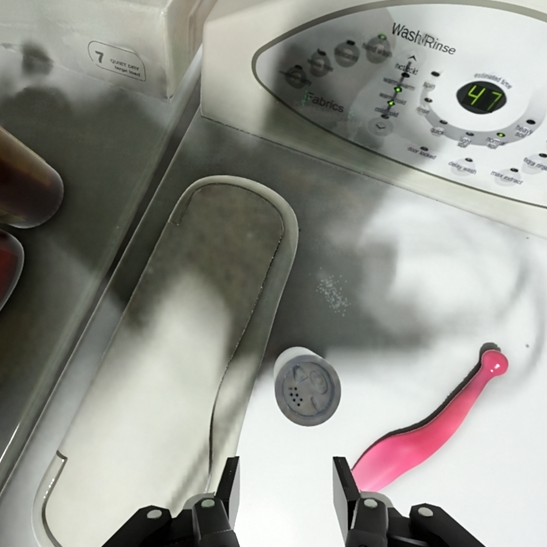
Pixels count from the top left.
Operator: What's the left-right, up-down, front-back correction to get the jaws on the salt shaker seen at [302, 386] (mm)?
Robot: 11 right, 31 up, 39 forward
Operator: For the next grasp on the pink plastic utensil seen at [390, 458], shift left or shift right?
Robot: right
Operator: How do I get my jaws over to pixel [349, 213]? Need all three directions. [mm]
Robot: 65 right, 157 up, 144 forward
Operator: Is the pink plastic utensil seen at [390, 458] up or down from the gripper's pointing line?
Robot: down
